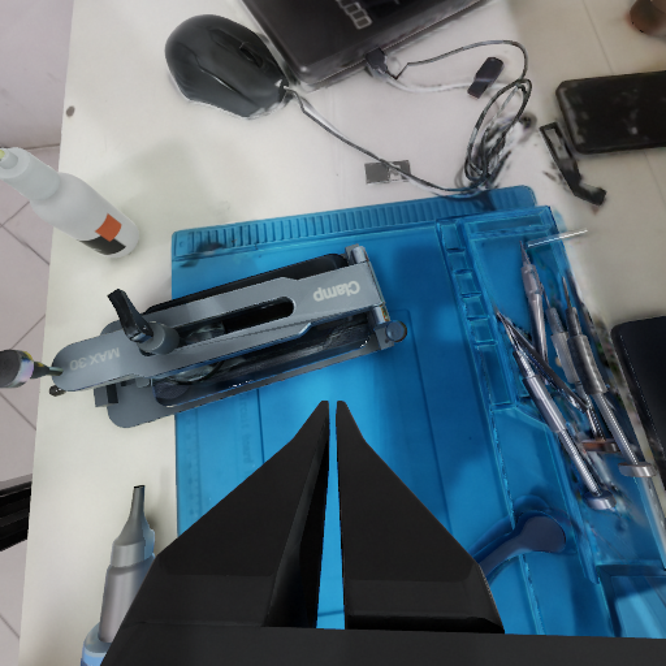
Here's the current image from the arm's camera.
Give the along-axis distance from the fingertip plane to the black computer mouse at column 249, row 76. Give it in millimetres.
219 mm

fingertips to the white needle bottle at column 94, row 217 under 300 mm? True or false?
true

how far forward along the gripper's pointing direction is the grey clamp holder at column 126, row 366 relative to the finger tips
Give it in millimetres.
47 mm

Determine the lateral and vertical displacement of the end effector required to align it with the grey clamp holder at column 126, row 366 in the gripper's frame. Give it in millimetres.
left: 121 mm, down: 11 mm

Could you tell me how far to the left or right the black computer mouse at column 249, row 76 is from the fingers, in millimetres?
left: 77 mm

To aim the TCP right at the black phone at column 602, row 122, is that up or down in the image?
up

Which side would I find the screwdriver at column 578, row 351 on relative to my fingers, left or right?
right

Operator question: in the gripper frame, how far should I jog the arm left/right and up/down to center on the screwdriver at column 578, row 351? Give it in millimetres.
right: 158 mm, down: 15 mm

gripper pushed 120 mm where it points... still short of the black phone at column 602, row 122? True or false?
true

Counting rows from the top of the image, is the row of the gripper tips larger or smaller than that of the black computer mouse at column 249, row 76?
larger

